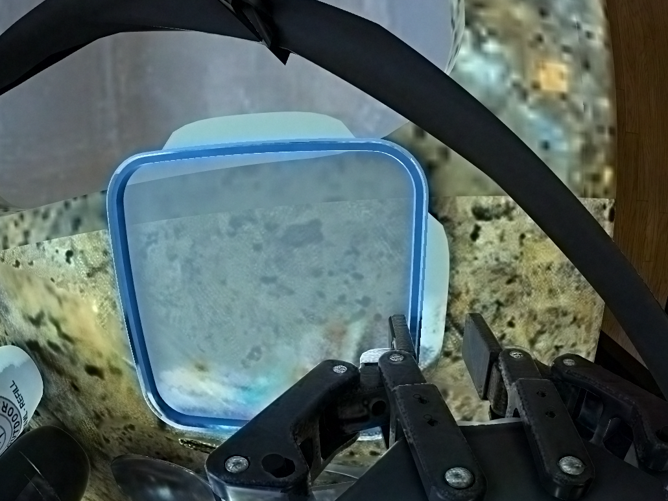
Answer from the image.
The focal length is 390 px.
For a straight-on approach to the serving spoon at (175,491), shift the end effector 18.1 centimeters to the left and 15.9 centimeters down.
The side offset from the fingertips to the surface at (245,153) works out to 8.9 centimeters to the left.
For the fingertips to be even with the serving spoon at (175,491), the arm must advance 3.4 centimeters.
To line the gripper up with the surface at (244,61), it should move 16.4 centimeters to the left and 19.2 centimeters up.
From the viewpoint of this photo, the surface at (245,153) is 17.5 centimeters away.
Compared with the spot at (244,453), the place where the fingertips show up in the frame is higher.
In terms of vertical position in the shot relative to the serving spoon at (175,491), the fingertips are further up.
